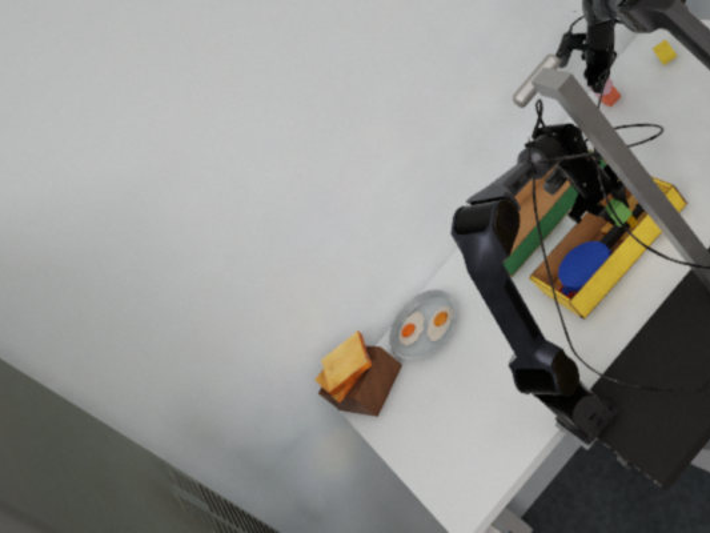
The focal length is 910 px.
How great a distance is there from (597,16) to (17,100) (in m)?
1.140

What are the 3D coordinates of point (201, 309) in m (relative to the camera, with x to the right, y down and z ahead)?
(-0.326, 0.092, 1.937)

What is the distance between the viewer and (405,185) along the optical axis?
2052 millimetres

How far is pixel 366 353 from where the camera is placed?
198.7cm

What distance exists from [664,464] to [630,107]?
915 mm

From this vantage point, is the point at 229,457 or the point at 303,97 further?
the point at 229,457

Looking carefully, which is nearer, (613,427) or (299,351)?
(613,427)

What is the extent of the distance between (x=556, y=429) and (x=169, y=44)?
3.332 ft

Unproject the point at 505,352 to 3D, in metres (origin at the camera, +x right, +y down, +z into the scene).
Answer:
(0.304, 0.173, 1.849)

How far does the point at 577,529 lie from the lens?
94.23 inches

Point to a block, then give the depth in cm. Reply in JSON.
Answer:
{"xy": [378, 375], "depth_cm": 199.4}

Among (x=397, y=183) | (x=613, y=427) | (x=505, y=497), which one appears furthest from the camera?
(x=397, y=183)

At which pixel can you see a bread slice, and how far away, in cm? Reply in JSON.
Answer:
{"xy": [340, 363], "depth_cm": 201.3}

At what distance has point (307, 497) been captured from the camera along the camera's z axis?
2.207 m

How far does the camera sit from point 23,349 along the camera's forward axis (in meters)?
1.802

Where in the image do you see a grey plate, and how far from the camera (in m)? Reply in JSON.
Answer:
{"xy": [428, 299], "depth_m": 2.109}

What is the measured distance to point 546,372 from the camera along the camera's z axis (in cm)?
149.3

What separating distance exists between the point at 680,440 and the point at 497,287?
371 millimetres

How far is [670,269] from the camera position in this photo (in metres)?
1.690

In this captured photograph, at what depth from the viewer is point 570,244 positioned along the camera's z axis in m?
1.855
